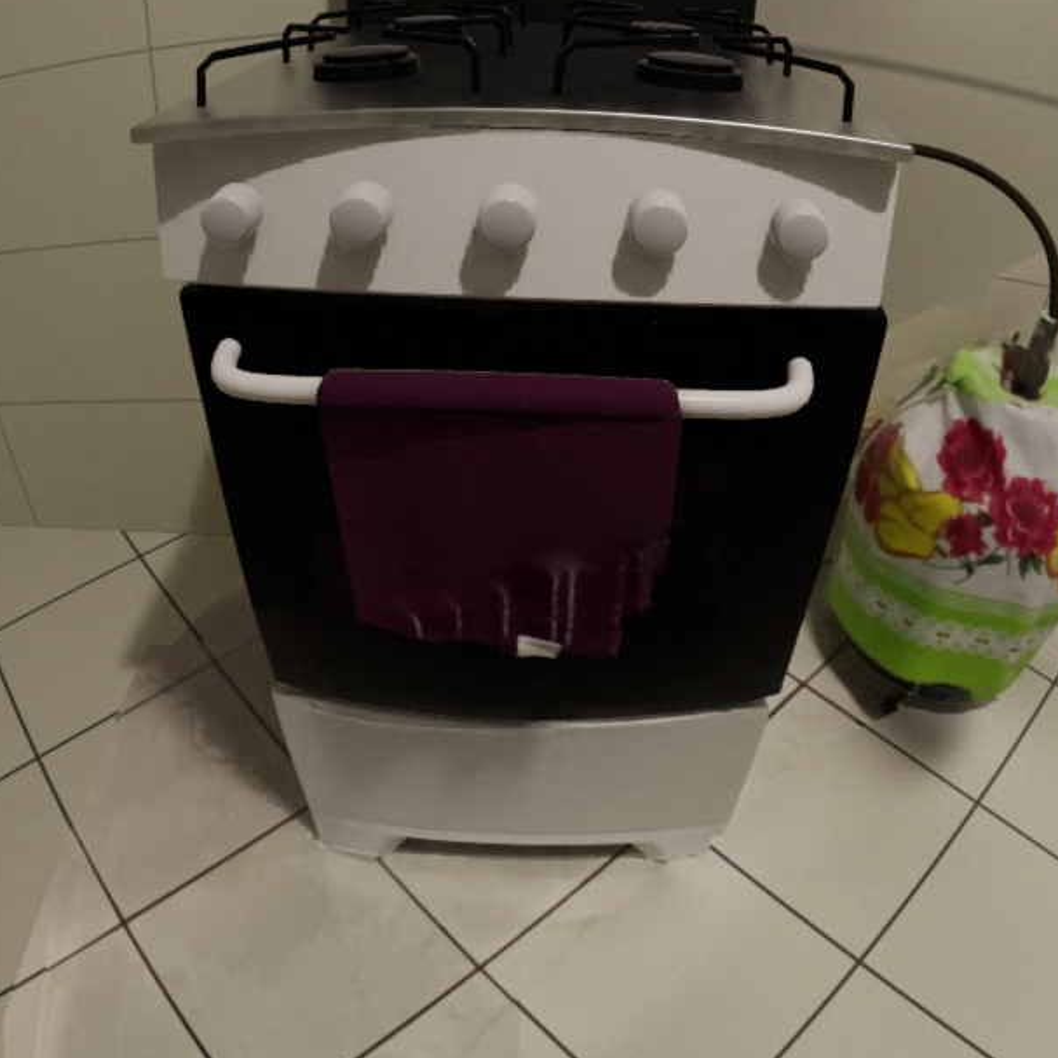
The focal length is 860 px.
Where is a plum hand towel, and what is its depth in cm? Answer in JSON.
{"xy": [563, 478], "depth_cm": 54.9}
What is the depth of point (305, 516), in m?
0.68
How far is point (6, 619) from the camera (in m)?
1.30
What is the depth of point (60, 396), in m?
1.31
